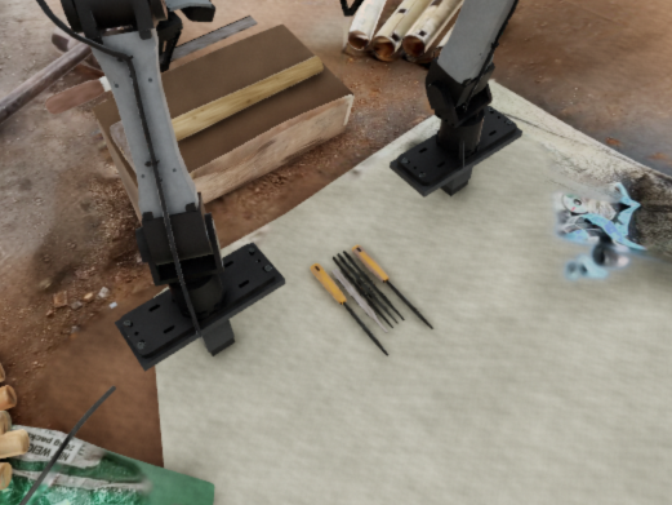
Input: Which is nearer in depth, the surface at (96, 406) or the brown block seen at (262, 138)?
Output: the surface at (96, 406)
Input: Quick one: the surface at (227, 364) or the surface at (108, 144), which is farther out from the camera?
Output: the surface at (108, 144)
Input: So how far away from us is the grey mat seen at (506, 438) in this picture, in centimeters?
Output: 75.4 cm
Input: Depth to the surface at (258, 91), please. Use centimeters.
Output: 101.1 cm
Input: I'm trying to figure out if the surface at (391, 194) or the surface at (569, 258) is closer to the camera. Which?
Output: the surface at (569, 258)
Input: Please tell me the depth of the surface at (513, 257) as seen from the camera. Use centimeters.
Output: 91.4 cm
